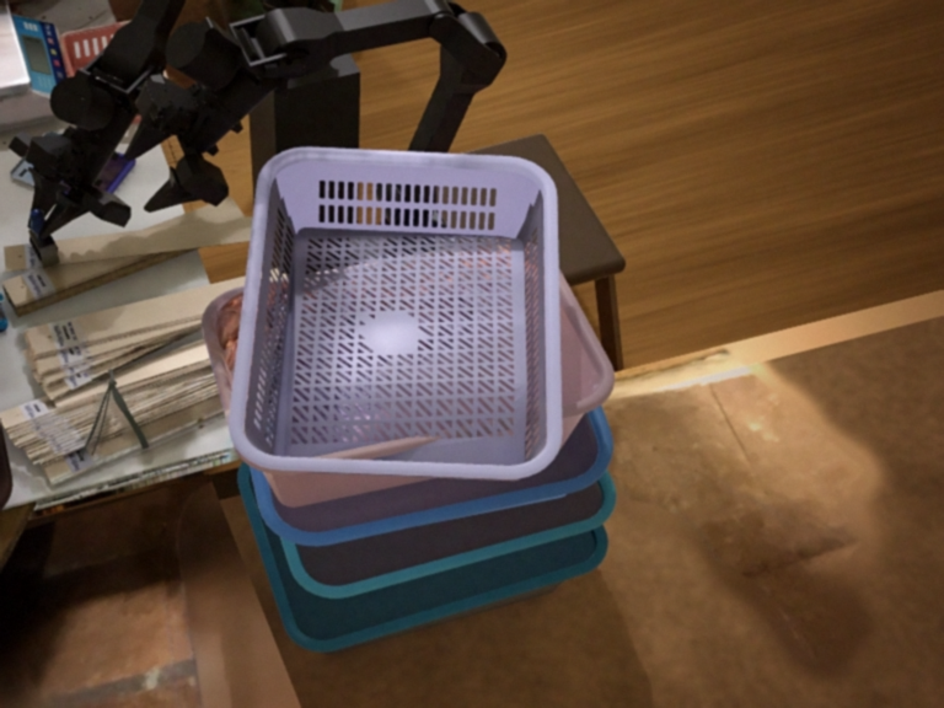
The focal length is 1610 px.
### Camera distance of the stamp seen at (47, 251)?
The depth is 2.12 meters.

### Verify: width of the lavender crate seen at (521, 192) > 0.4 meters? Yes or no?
No.

